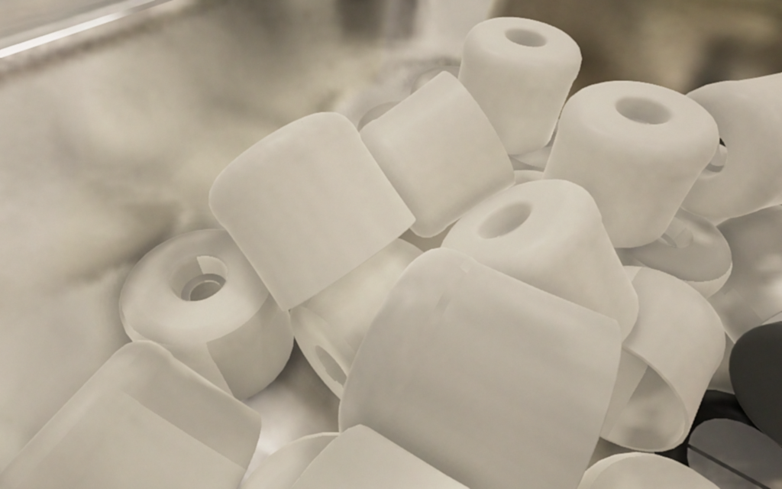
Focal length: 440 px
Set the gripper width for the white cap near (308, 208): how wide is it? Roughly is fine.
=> 0.05m
